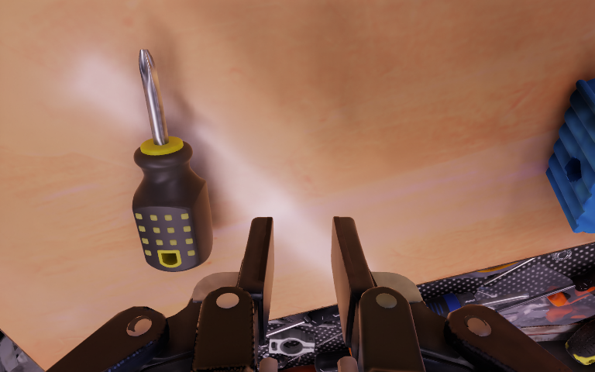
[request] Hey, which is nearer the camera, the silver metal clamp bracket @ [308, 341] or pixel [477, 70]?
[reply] pixel [477, 70]
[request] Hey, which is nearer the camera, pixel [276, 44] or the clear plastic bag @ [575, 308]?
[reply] pixel [276, 44]
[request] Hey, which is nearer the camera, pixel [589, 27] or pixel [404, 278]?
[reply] pixel [404, 278]
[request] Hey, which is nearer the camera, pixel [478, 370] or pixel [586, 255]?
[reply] pixel [478, 370]
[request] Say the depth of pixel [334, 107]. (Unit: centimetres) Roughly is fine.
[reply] 16cm
